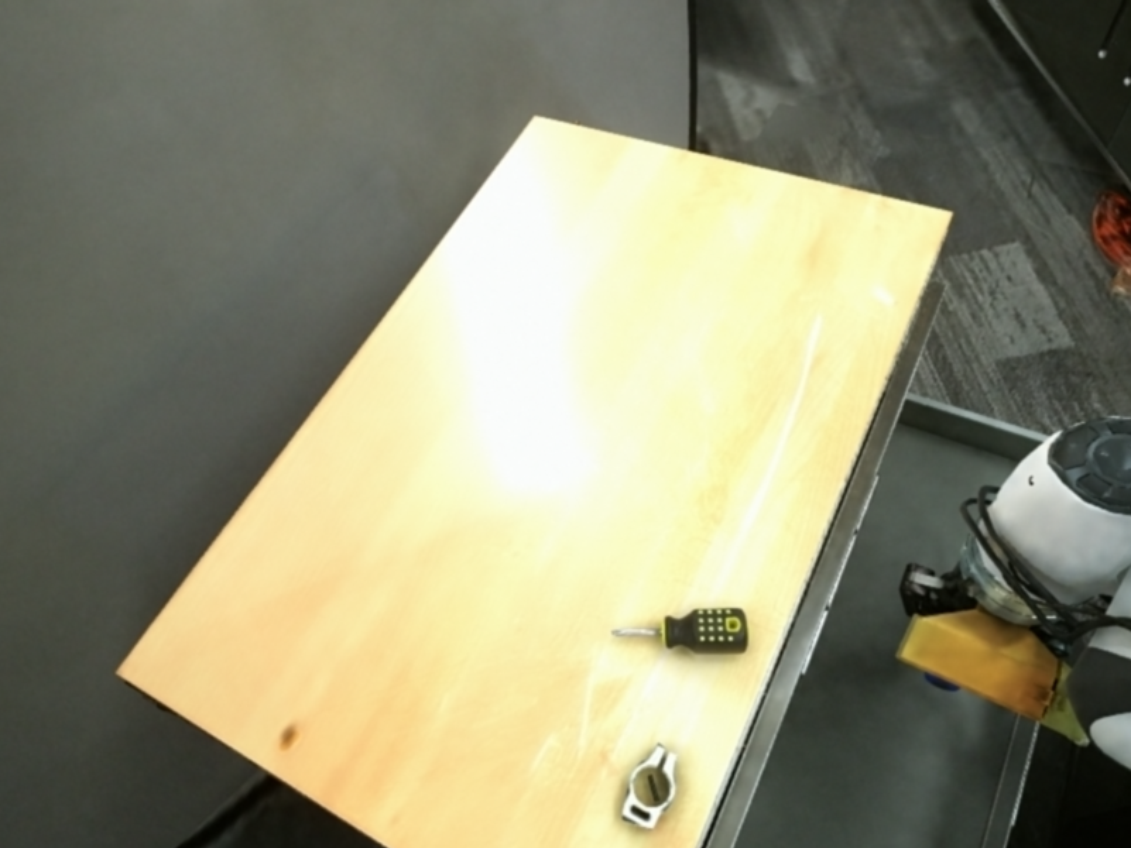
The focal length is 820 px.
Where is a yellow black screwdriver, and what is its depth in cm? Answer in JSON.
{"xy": [719, 631], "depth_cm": 57.4}
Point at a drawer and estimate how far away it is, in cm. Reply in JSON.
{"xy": [821, 577], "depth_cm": 67.5}
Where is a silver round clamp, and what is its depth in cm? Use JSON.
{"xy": [640, 821], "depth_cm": 53.2}
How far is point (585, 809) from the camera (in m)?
0.557
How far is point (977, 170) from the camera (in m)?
1.936
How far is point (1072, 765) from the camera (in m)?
1.265
